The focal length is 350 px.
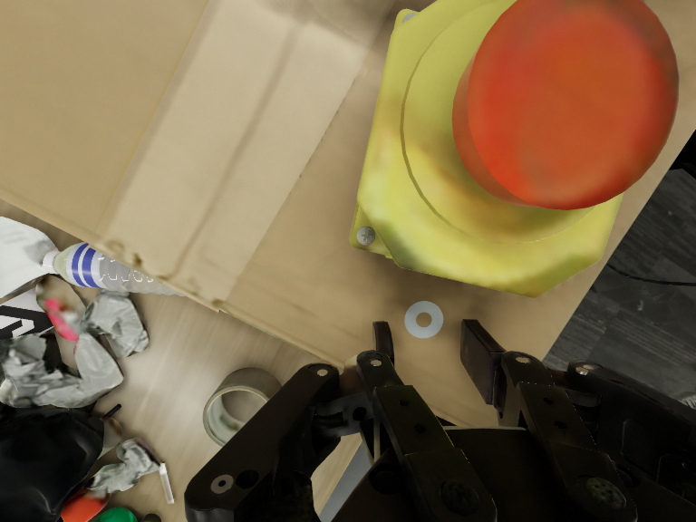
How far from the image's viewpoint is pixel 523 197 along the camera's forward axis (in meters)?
0.069

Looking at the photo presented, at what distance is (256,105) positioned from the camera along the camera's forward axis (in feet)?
0.512

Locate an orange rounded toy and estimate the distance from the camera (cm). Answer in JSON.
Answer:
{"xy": [88, 502], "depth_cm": 45.0}

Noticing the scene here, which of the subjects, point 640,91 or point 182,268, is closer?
point 640,91

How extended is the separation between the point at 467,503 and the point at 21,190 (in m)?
0.216

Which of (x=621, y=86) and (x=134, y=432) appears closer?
(x=621, y=86)

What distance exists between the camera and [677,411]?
0.091m

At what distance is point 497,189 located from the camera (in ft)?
0.243

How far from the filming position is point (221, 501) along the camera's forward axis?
0.235 feet

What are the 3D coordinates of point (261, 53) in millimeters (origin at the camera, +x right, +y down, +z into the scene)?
(-38, -91, 153)

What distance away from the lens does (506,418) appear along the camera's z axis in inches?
4.49

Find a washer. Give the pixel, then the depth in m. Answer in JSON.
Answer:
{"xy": [425, 307], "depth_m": 0.170}

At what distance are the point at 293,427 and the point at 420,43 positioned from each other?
105mm

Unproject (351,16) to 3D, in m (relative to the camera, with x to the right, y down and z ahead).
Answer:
(0.001, -0.106, 0.151)

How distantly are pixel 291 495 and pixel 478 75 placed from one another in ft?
0.313

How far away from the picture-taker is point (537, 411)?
89mm

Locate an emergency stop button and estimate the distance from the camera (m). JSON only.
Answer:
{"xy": [543, 102], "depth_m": 0.065}

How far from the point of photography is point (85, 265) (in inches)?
14.90

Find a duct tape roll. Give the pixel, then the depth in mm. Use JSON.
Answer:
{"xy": [251, 377], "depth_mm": 428}

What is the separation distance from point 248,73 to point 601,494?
0.179m

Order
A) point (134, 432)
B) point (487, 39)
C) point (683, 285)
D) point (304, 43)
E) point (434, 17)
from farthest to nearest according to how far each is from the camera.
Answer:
1. point (683, 285)
2. point (134, 432)
3. point (304, 43)
4. point (434, 17)
5. point (487, 39)

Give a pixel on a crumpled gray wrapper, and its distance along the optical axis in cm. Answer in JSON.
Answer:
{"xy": [24, 362], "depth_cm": 41.6}

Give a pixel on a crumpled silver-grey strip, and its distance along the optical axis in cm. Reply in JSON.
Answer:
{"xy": [121, 481], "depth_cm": 46.3}
